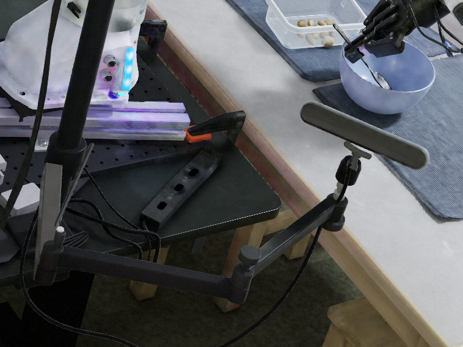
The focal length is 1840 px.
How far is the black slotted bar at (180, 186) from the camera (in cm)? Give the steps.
Real size ≈ 3.4 cm
Edge pixels: (172, 179), (189, 195)
Size in pixels = √((189 - 172)² + (195 - 179)²) = 23 px
Depth = focal length · real size / size in pixels = 1840 · 3.4 / 23 = 272.0 cm
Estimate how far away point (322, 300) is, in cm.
364.0
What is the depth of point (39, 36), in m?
2.555
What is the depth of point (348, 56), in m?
2.804
